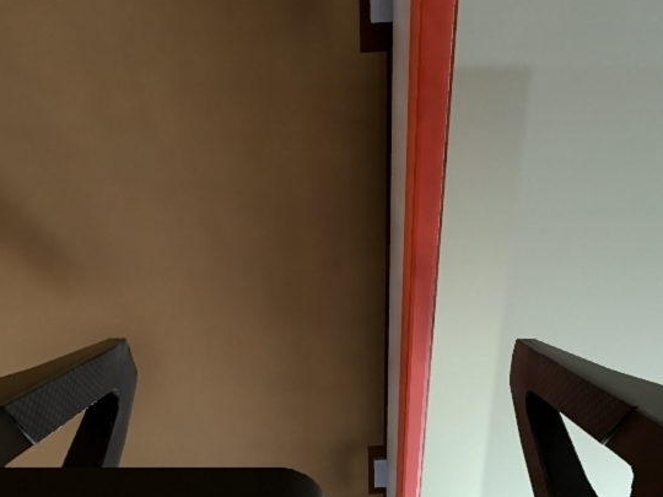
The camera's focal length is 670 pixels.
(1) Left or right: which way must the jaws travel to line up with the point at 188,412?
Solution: Left
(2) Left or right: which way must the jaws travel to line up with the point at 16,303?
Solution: Left
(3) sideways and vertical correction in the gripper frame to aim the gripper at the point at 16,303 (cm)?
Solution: Left 7.6 centimetres and up 1.2 centimetres
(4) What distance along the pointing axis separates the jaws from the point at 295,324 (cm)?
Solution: ~1.3 centimetres
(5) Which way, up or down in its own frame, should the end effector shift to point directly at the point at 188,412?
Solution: Down
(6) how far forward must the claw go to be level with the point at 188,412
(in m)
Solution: ~0.021 metres
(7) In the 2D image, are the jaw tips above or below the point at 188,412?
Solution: Above
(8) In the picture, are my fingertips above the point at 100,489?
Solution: Yes
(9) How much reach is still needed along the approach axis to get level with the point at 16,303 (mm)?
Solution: ~8 millimetres
